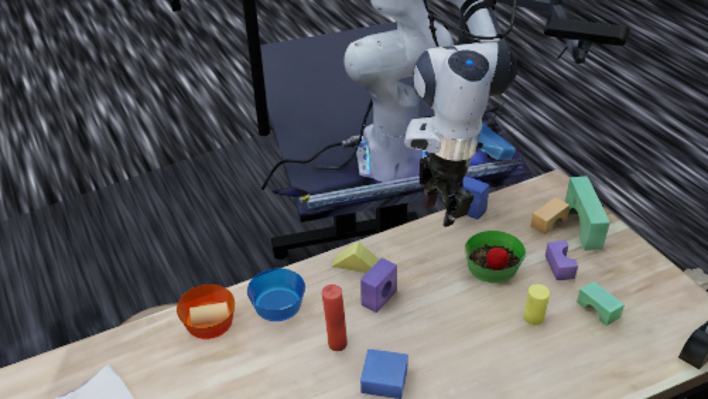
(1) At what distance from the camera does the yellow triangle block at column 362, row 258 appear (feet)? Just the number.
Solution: 5.2
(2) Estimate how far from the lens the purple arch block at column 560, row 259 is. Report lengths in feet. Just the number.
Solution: 5.0
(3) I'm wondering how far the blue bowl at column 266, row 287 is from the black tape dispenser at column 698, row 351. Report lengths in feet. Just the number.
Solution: 2.6
